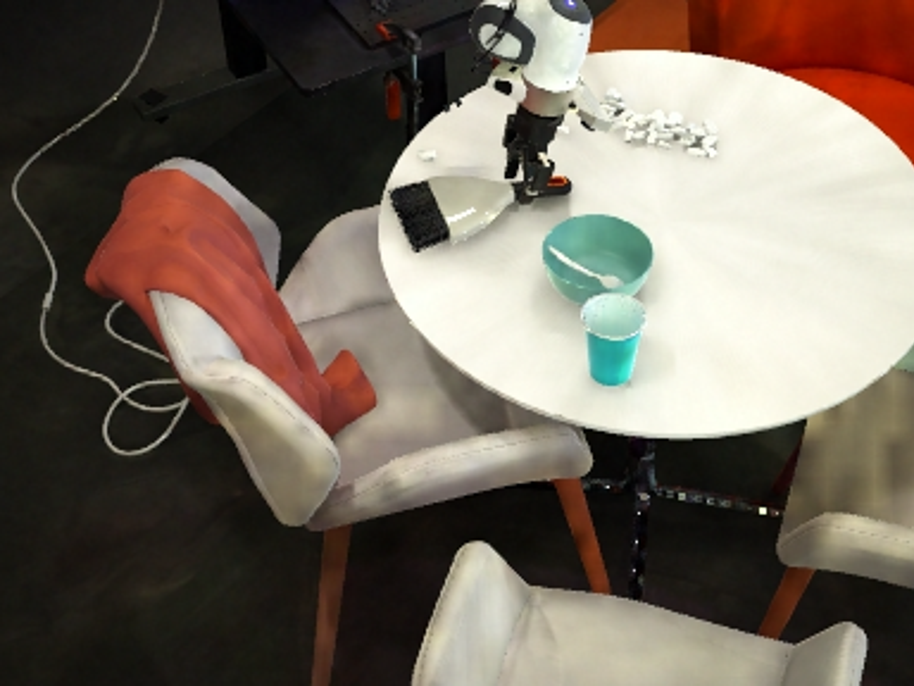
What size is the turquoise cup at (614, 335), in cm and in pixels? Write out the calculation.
Physical span: about 13.5 cm
Endpoints: (614, 293), (614, 385)
Apparent span = 385 - 293 = 92 px
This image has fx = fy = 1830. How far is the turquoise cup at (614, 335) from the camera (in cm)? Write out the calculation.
Distance = focal length * physical span / apparent span = 1830 * 13.5 / 92 = 268.5 cm
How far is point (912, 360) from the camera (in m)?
3.125
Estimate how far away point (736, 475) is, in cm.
355.9
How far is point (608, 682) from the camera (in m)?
2.663
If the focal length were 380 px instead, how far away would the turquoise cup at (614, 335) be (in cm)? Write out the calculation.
Distance = focal length * physical span / apparent span = 380 * 13.5 / 92 = 55.8 cm
